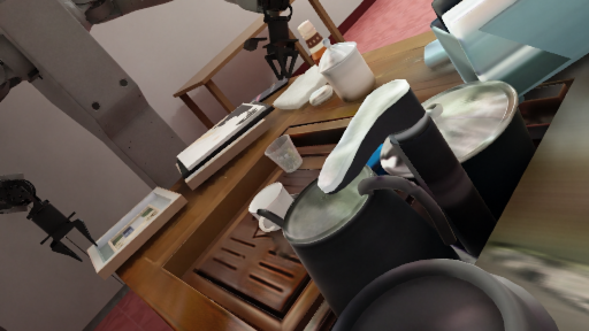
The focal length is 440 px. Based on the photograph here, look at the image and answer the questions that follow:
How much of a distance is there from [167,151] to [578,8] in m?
1.351

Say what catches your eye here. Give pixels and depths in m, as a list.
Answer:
- black electric kettle (402, 113): 0.390 m
- white lidded mug (350, 77): 0.872 m

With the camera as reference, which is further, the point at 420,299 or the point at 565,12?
the point at 565,12

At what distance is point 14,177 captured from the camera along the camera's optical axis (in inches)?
40.78

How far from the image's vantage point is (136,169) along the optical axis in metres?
1.599

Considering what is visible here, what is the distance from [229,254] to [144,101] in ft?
2.930

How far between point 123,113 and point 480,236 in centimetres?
130.8

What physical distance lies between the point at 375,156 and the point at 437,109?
0.232 m

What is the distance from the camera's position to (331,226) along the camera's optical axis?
15.54 inches

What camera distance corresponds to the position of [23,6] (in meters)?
1.304

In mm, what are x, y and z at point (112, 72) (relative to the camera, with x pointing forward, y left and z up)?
(1436, 598, 304)

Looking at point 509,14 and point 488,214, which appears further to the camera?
point 509,14

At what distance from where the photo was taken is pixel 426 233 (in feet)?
1.430

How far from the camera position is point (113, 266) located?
1.002 m

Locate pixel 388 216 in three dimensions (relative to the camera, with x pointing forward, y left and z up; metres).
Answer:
(0.408, -0.087, -0.048)

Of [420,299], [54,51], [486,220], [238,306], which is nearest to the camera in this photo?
[420,299]

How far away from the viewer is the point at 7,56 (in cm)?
133.8

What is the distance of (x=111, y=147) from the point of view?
1.591 meters
